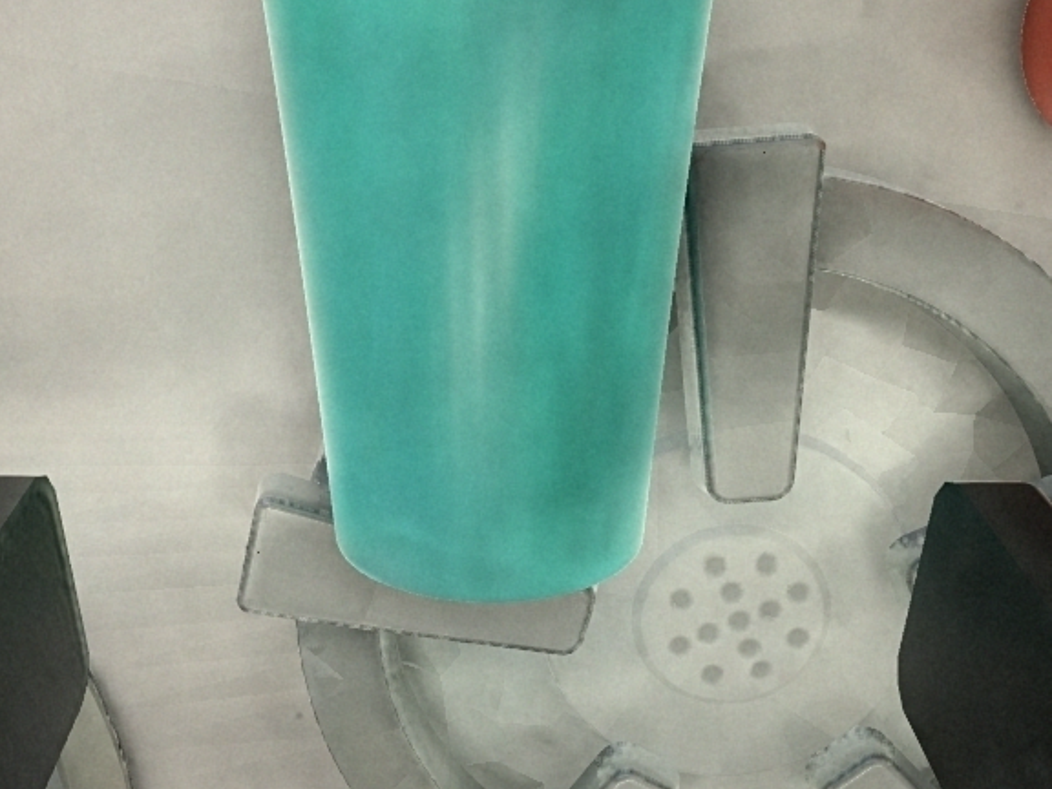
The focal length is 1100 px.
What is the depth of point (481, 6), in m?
0.097
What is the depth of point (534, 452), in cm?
11.3
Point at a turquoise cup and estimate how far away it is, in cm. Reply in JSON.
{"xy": [479, 97], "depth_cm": 10.0}
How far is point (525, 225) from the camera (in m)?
0.104
